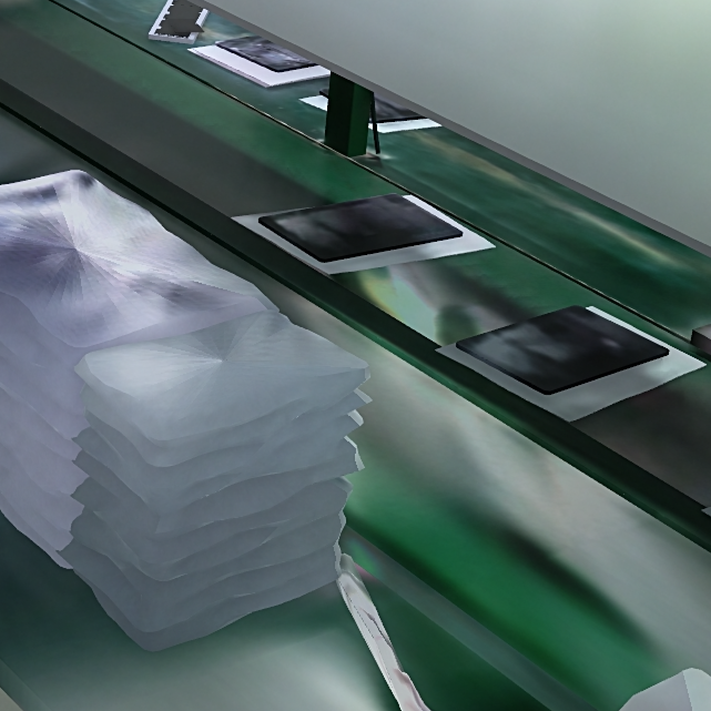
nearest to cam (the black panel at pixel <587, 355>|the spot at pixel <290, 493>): The spot at pixel <290, 493>.
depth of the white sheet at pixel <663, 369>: 8 feet.
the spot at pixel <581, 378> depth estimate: 8 feet.
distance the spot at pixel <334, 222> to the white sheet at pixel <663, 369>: 2 feet.
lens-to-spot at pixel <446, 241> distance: 9 feet.
